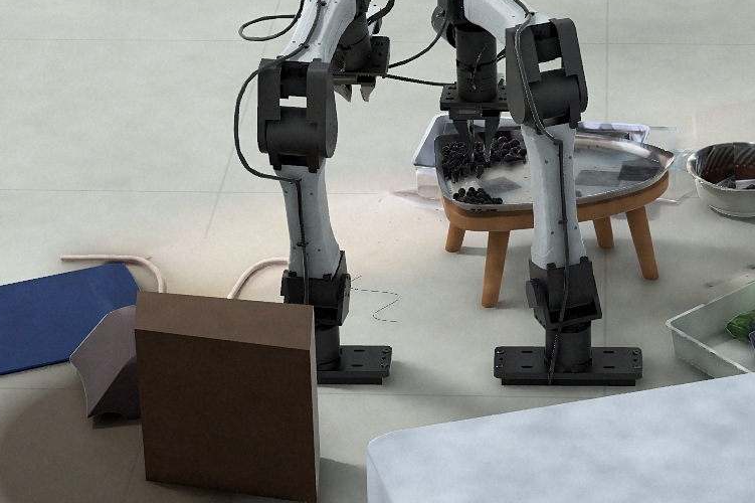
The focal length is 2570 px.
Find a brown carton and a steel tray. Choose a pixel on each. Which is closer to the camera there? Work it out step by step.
Brown carton: pixel (205, 359), depth ~ 315.2 cm
Steel tray: pixel (606, 157), depth ~ 372.1 cm
Depths: 315.2 < 372.1
Answer: brown carton
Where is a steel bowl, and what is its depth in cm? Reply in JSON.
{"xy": [716, 167], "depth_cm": 397.9}
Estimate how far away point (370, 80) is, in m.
3.561
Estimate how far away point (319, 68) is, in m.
3.243
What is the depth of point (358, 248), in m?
3.818
